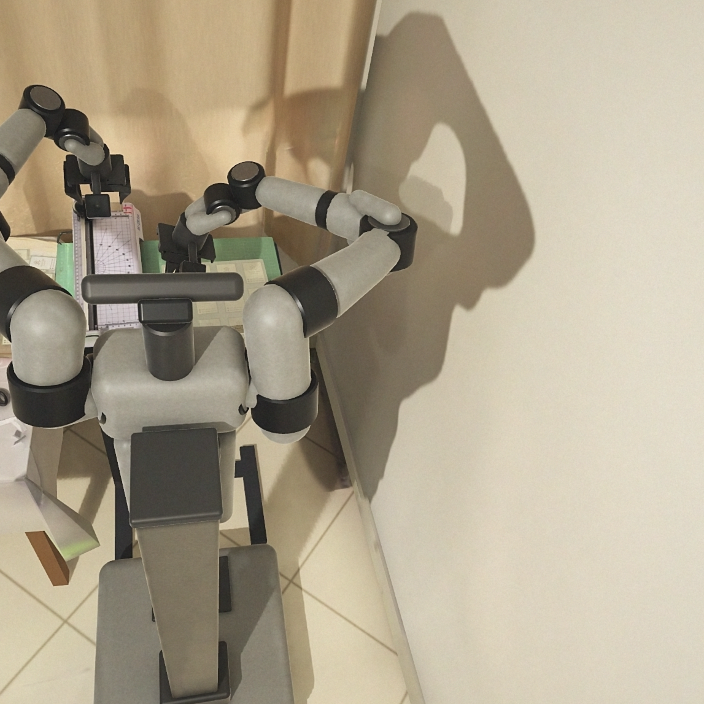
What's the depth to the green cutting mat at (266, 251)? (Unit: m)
Estimated at 1.51 m.
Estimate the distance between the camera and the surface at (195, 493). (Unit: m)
About 0.83 m.
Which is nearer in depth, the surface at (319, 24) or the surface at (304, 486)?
The closer one is the surface at (319, 24).
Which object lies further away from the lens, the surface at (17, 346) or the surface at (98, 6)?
The surface at (98, 6), it's more distant.
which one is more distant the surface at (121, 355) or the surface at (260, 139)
The surface at (260, 139) is farther.
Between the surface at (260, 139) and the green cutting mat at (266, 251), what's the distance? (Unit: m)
Just about 0.34 m.
